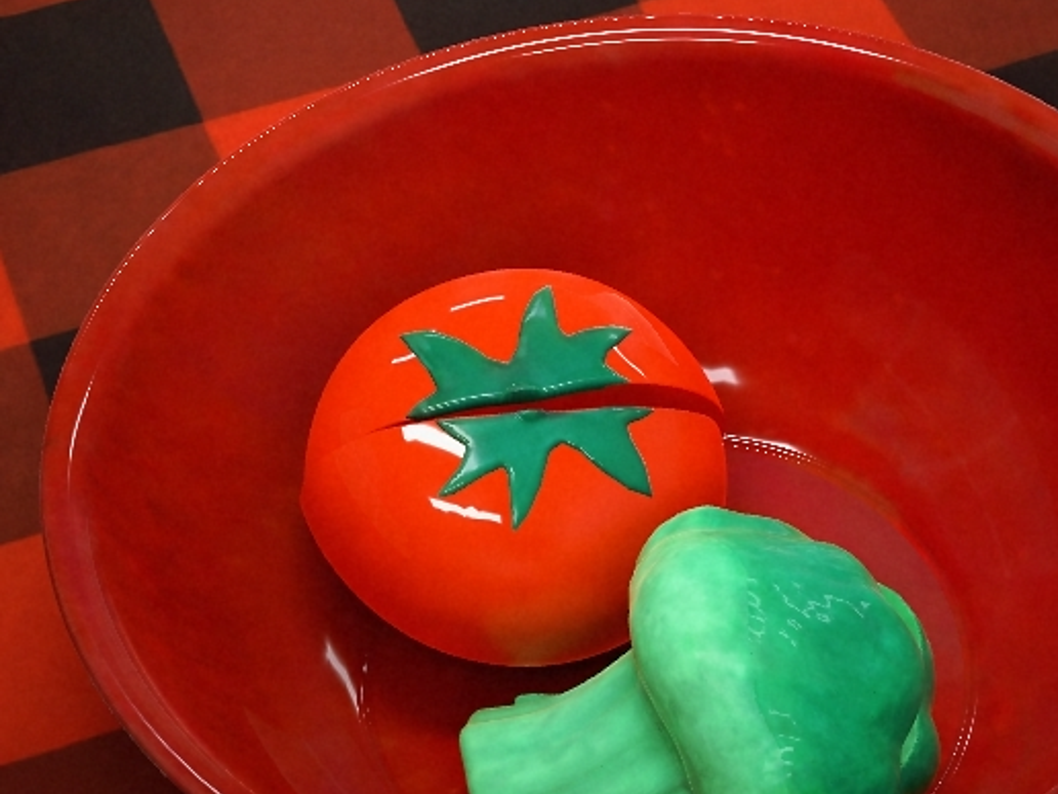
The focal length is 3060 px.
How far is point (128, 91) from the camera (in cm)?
53.3
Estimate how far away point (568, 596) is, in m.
0.413
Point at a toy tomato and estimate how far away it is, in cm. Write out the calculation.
Pixel: (601, 427)
Opposite edges: (395, 627), (628, 297)
Apparent span = √((628 − 395)² + (627 − 297)²) = 404 px
True span ≈ 5.7 cm
Depth = focal length × true span / apparent span = 3060 × 5.7 / 404 = 43.2 cm
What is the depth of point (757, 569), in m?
0.389
